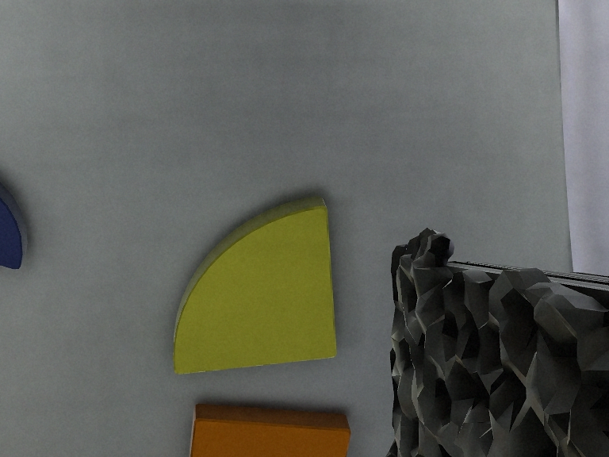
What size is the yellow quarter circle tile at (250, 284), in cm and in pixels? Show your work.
True span ≈ 2.2 cm
Opposite edges: (184, 291), (331, 276)
Apparent span = √((331 − 184)² + (291 − 276)²) = 148 px
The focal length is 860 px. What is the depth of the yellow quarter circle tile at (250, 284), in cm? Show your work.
Depth = focal length × true span / apparent span = 860 × 2.2 / 148 = 12.8 cm
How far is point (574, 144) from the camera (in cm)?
12.8
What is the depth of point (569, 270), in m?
0.136
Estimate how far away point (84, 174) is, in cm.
12.9
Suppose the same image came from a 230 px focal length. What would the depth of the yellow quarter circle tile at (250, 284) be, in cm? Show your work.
Depth = focal length × true span / apparent span = 230 × 2.2 / 148 = 3.4 cm
